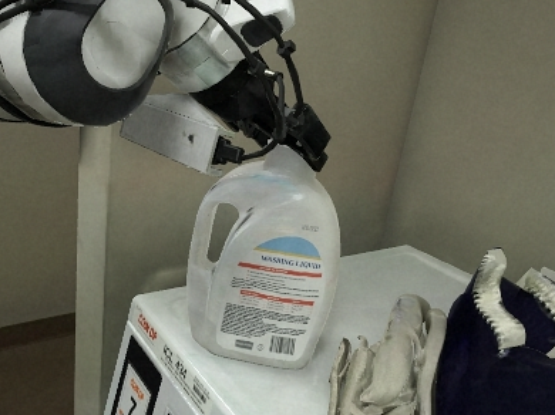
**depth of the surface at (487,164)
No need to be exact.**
102 centimetres

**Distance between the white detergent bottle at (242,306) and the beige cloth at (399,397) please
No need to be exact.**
20 centimetres

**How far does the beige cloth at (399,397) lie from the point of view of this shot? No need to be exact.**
48 centimetres

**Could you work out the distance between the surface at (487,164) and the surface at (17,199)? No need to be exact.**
191 centimetres

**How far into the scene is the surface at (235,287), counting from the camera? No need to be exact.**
55 centimetres

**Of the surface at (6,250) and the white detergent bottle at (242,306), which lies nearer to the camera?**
the white detergent bottle at (242,306)

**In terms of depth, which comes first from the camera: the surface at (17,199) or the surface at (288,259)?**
the surface at (288,259)

